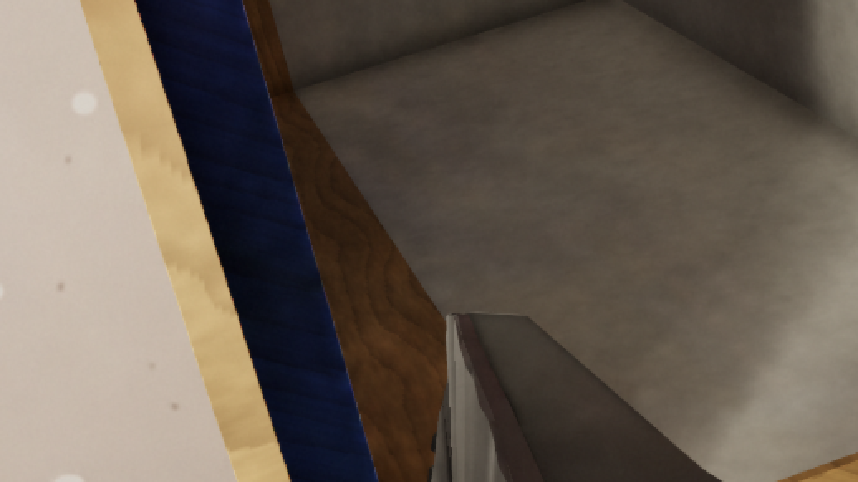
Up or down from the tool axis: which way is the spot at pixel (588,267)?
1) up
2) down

2) down

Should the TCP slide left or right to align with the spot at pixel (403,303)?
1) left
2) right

2) right

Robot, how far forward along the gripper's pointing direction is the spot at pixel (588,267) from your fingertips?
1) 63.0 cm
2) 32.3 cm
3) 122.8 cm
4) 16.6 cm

4) 16.6 cm

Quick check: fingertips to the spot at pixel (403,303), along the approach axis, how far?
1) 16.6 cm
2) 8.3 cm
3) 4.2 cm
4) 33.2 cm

1) 16.6 cm

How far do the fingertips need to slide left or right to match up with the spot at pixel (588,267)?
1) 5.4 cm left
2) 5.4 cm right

2) 5.4 cm right

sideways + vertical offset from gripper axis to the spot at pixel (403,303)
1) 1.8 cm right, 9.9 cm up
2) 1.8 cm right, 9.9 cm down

2) 1.8 cm right, 9.9 cm down

